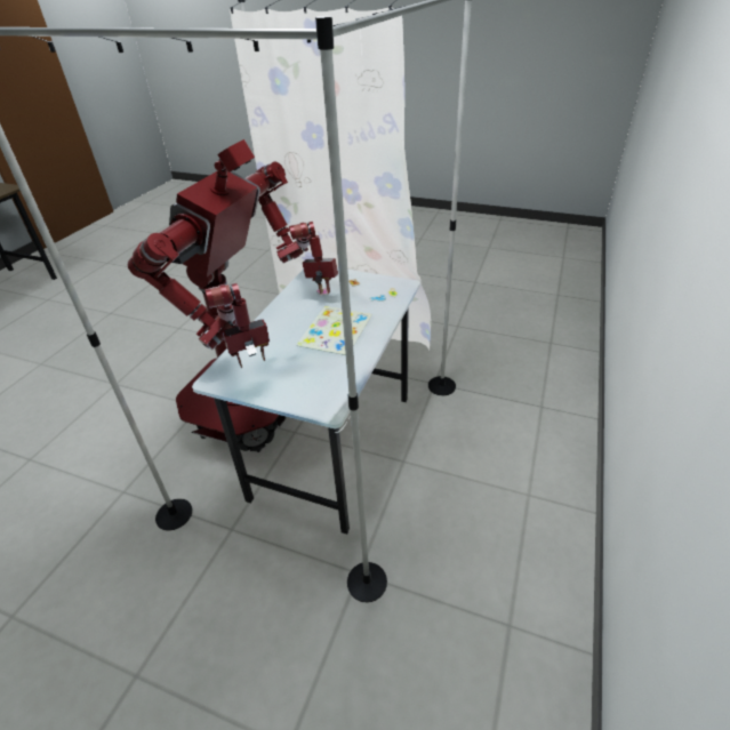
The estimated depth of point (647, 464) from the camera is 1.6 metres.
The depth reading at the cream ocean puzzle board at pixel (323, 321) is 2.1 metres.
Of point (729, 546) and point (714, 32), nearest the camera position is point (729, 546).
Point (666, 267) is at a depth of 1.8 metres.
